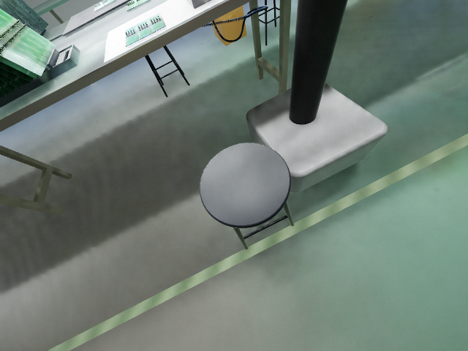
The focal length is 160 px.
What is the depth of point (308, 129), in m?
0.748
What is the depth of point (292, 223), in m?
0.768
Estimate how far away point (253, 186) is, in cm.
48.4
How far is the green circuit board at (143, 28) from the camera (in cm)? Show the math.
Physical size ≈ 13.6 cm
Edge pixels: (125, 38), (162, 19)
Size in pixels = √((162 - 125)² + (38 - 19)²) = 42 px
Depth = focal length × physical size / size in pixels = 160 × 13.6 / 42 = 51.8 cm
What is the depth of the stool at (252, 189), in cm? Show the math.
Physical size ≈ 27.7 cm
Edge pixels: (208, 213), (289, 171)
Size in pixels = √((289 - 208)² + (213 - 171)²) = 91 px
Depth = focal length × physical size / size in pixels = 160 × 27.7 / 91 = 48.7 cm
